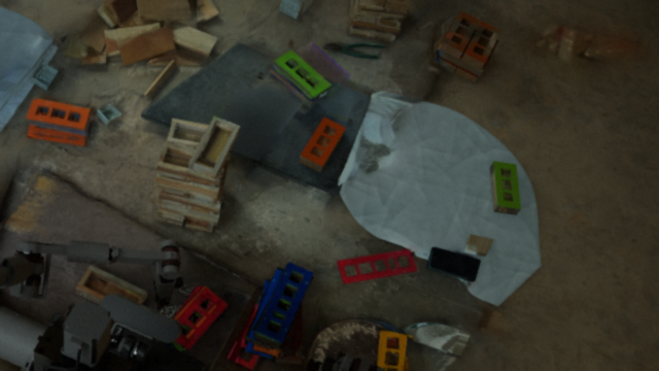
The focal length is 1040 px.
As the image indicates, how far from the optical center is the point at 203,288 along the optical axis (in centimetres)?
296.8

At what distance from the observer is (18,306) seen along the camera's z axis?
2.870 meters

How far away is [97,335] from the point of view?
1454 millimetres

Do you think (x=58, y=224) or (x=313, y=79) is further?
(x=313, y=79)

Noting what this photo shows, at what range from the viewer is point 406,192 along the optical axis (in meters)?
3.403

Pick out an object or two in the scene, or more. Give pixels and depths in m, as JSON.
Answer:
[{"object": "yellow frame panel", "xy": [382, 339], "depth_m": 3.050}, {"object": "red frame panel", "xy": [360, 259], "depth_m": 3.238}, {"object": "green face plate", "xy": [302, 81], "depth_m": 3.457}, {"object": "green handled pliers", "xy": [330, 45], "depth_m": 3.677}, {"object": "white sheet", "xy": [418, 172], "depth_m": 3.456}, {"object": "open wooden box", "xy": [214, 145], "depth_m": 2.936}]

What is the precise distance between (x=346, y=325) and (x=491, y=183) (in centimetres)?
78.4

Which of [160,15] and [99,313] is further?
[160,15]

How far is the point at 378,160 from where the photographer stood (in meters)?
3.426

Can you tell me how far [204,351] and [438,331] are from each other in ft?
2.320

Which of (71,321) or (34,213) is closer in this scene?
(71,321)

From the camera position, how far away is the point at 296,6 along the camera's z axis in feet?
11.976

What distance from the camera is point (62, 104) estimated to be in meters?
3.260

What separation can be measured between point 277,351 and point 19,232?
0.821 m

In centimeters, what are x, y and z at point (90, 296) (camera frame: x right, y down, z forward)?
(-67.1, 31.0, 290.6)

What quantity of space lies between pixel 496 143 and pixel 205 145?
3.789ft

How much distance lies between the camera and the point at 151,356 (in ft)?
6.722

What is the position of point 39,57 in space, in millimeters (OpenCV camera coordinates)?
(-944, -418, 3378)
